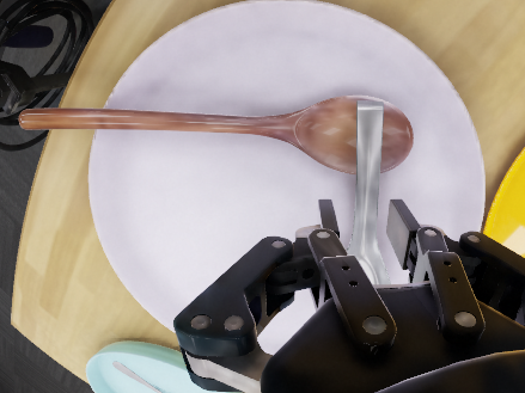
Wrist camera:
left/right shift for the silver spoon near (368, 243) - right by 1 cm
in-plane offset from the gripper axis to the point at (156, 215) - left by 13 cm, down by 1 cm
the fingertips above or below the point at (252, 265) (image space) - above
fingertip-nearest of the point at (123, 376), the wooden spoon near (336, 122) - the wooden spoon near (336, 122)
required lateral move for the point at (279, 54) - left
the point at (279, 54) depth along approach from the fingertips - 2 cm
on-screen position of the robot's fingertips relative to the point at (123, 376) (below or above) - above
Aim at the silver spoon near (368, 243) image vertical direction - down
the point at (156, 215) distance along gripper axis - 2 cm
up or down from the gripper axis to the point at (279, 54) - up
